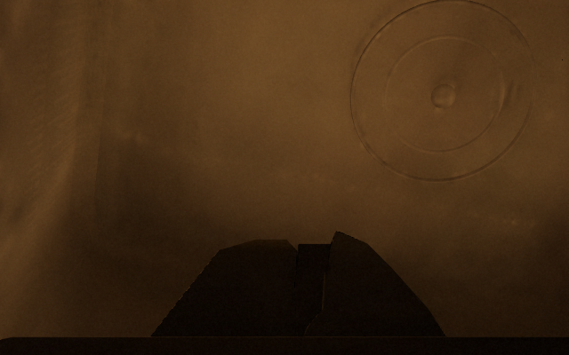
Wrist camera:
A string stretched from the point at column 292, row 41 to the point at column 76, row 297 would measure 0.103 m.
The z-distance from the camera to the point at column 208, row 53 is 0.182 m.
The distance between the lens and the point at column 76, row 297 is 0.171 m.
The point at column 358, row 151 lies at a distance from the point at column 208, row 53 of about 0.059 m.
Taking depth into account, the point at column 417, row 184 and the point at column 125, row 307 are 0.105 m apart.
In camera coordinates, the point at column 292, row 41 has a depth of 0.180 m.
